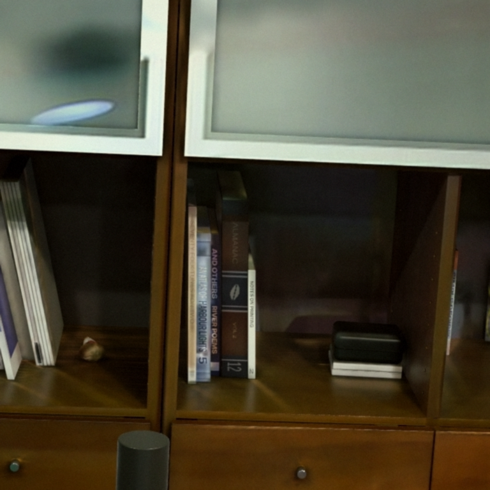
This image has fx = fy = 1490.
How wide does the black box near 355,337 measure?
A. 0.06 meters
B. 0.10 meters
C. 0.19 meters
D. 0.03 meters
B. 0.10 meters
depth from camera for the thin tall pale book near 192,288
A. 2.05 meters
B. 3.89 meters
A. 2.05 meters
From where this photo was taken, how far away is the flat white book near 393,369?
A. 8.50 meters
B. 4.28 meters
C. 2.15 meters
C. 2.15 meters
